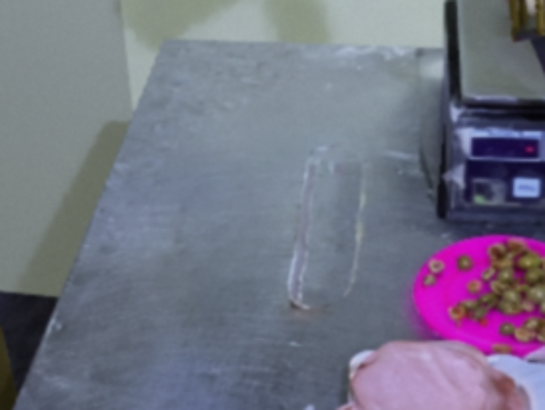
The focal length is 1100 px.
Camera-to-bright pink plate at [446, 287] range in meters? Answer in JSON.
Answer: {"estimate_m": 1.17}
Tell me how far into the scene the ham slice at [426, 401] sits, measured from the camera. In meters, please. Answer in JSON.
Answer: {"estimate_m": 1.01}
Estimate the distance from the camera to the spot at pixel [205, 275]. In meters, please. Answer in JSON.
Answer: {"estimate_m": 1.19}
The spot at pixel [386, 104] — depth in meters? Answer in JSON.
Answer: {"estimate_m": 1.44}
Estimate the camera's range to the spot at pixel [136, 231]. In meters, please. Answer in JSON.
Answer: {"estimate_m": 1.25}
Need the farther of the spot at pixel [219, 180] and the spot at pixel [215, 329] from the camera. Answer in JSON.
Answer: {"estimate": "spot at pixel [219, 180]"}
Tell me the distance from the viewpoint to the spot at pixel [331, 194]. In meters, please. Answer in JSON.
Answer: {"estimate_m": 1.30}
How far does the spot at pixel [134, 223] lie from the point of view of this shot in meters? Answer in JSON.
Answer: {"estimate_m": 1.26}
